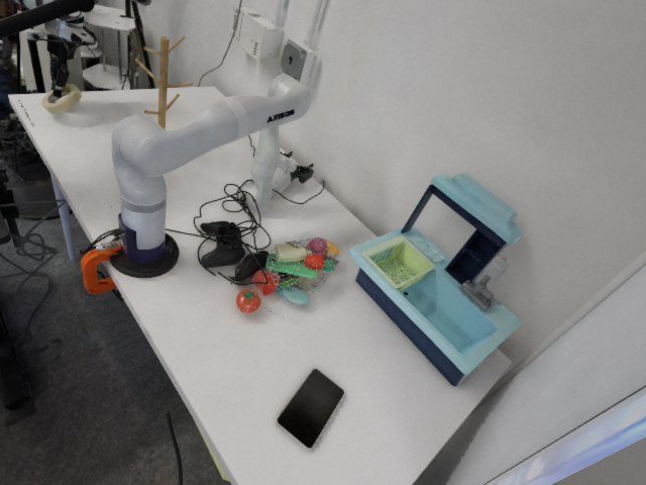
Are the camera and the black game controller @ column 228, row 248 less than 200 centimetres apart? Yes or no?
Yes.
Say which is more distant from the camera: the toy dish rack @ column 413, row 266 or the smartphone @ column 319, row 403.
The toy dish rack.
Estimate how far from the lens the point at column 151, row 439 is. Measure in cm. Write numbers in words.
One hundred thirty centimetres.
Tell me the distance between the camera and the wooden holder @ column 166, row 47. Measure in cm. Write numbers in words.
One hundred four centimetres.
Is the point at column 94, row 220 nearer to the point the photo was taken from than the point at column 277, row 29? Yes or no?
Yes.
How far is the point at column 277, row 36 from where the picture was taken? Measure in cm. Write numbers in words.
One hundred thirty-four centimetres.
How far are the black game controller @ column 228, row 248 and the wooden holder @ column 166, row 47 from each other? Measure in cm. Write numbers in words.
Fifty-nine centimetres.
